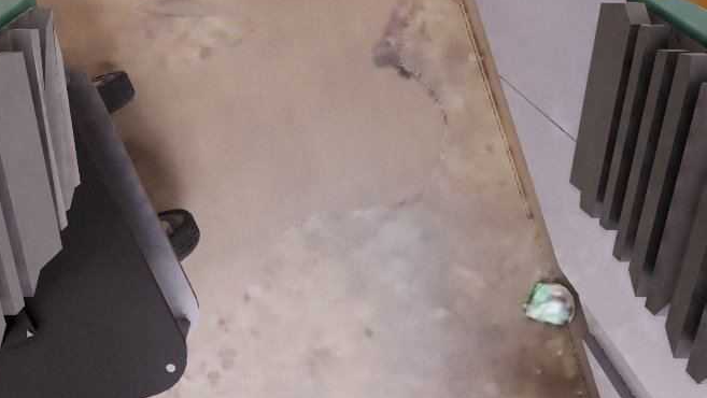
Input: Give your best guess for how wide the small wrapper is. Report lengths in cm. Digits only.
Output: 8
